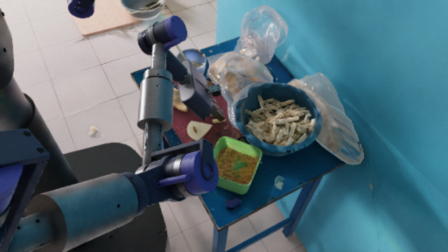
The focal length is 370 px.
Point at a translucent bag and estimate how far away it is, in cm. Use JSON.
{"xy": [332, 111], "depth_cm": 100.7}
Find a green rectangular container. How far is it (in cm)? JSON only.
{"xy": [233, 144], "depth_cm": 100.4}
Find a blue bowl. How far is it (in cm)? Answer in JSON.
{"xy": [272, 89], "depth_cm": 108.2}
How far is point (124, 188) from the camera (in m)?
0.518
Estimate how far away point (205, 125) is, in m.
1.080
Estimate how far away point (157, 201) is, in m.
0.606
